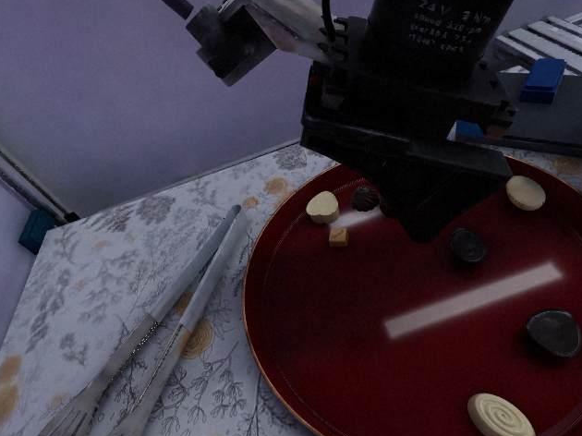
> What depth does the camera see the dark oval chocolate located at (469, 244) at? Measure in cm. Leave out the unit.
30.9
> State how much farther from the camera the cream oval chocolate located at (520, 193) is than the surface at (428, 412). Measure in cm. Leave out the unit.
8.0
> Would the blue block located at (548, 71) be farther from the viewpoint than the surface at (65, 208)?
No.
